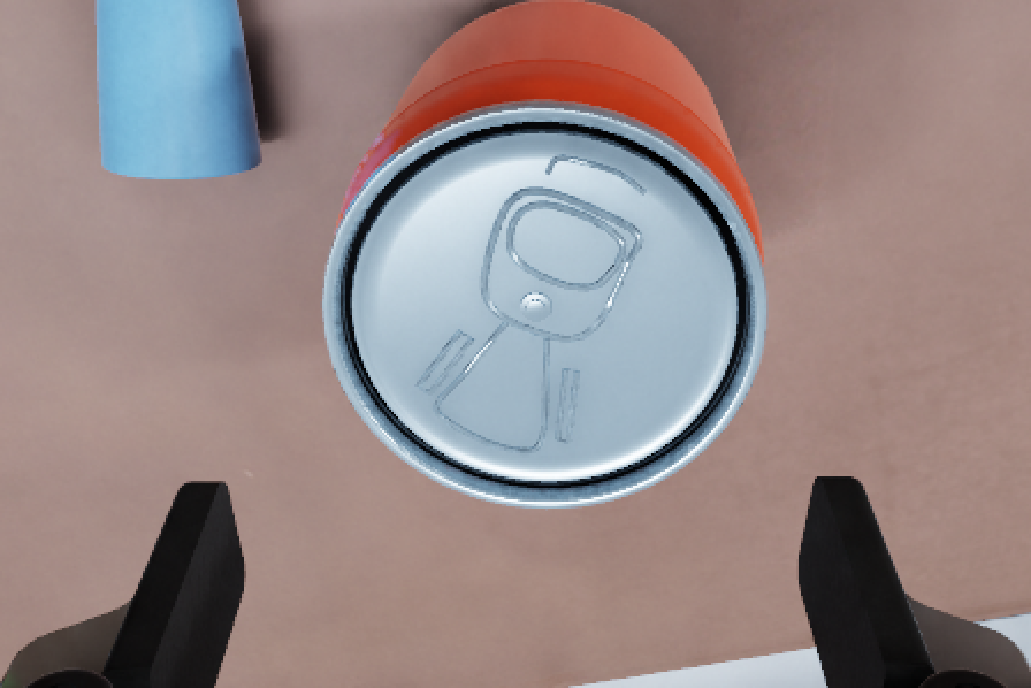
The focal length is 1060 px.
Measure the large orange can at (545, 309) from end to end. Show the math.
Real span ≈ 22.8 cm
Edge pixels: (545, 0), (545, 508)
Apparent span = 508 - 0 = 508 px
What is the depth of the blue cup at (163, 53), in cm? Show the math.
Real span ≈ 6.9 cm
Edge pixels: (96, 56), (245, 50)
Apparent span = √((245 - 96)² + (56 - 50)²) = 149 px
Distance = focal length × real span / apparent span = 1060 × 6.9 / 149 = 49.1 cm
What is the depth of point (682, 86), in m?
0.441
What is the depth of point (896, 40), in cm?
54.3
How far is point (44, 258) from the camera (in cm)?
62.7
